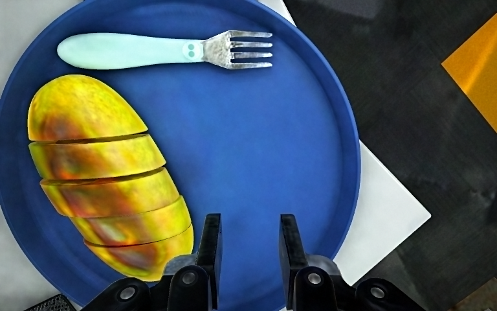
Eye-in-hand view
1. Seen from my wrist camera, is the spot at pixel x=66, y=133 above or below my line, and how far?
1.4 in up
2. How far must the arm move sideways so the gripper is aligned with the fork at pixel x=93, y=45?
3.8 in left
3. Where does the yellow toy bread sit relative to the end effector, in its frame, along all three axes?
3.1 in left; 0.2 in up; 1.5 in forward
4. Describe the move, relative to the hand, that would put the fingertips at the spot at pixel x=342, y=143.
2.6 in right; 0.8 in up; 3.0 in forward
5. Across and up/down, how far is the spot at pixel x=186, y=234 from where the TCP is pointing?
1.8 in left; 1.6 in down
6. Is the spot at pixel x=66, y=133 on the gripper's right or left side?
left
